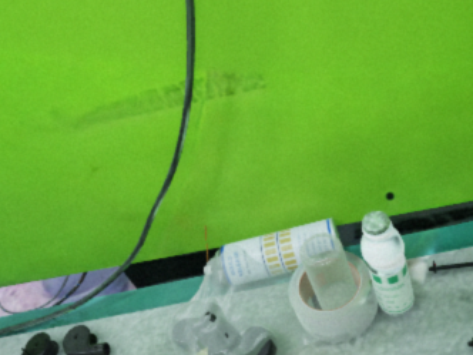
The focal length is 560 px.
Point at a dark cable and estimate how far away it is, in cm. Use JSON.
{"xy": [190, 46], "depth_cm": 56.8}
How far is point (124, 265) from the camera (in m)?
0.787
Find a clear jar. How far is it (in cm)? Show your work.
Position in the image: (335, 267)
Edges: (309, 278), (347, 262)
Size in pixels = sqrt((347 - 309)^2 + (278 - 262)^2) = 41 px
Real size: about 4.9 cm
Distance = focal length * real size / size in pixels = 560 * 4.9 / 41 = 66.9 cm
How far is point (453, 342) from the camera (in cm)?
65.1
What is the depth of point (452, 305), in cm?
68.5
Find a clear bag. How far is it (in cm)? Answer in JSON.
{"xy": [238, 287], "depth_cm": 74.2}
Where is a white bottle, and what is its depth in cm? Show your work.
Position in the image: (395, 301)
Edges: (369, 273), (407, 266)
Size in pixels = sqrt((407 - 369)^2 + (273 - 266)^2) = 39 px
Real size: about 4.4 cm
Distance = focal length * real size / size in pixels = 560 * 4.4 / 39 = 63.2 cm
